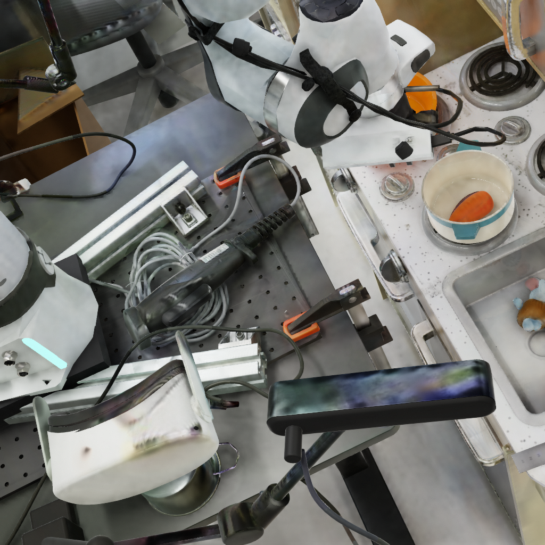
Input: Give the depth of the orange toy carrot at (473,209) relative to the camera. Use a full sentence.
Output: The orange toy carrot at (473,209) lies at roughly 1292 mm from the camera.
Input: Give the depth of the cream container at (466,179) relative to the camera. Use a full sentence.
Output: The cream container at (466,179) lies at roughly 1343 mm from the camera.
Input: Give the depth of the white curved shell at (151,435) relative to the camera. Use a full sentence.
Output: The white curved shell at (151,435) lies at roughly 916 mm from the camera.
Input: Give the depth of the stove knob at (395,187) relative to the camera. Use a full sentence.
Output: The stove knob at (395,187) lies at roughly 1385 mm from the camera.
Input: Give the depth of the spot at (477,80) relative to the camera. Use a full sentence.
Output: The spot at (477,80) lies at roughly 1455 mm from the camera.
Input: Give the depth of the spot at (212,104) relative to the camera. Use a full sentence.
Output: The spot at (212,104) lies at roughly 1351 mm from the camera.
